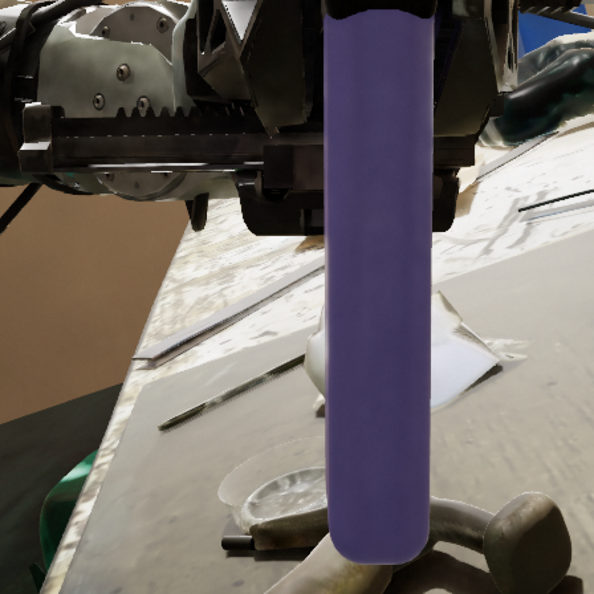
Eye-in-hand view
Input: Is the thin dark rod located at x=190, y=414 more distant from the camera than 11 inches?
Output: yep
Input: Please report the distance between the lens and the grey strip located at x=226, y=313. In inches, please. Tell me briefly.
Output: Somewhere near 33.9 inches.
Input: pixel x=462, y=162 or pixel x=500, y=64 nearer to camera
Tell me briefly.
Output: Going with pixel x=500, y=64.
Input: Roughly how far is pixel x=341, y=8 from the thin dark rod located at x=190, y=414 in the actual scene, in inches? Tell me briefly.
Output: The distance is about 19.6 inches.
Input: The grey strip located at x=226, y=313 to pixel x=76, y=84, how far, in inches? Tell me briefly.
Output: Best guess: 21.8 inches.
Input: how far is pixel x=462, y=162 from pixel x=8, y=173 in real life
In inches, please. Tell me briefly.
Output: That's roughly 8.2 inches.
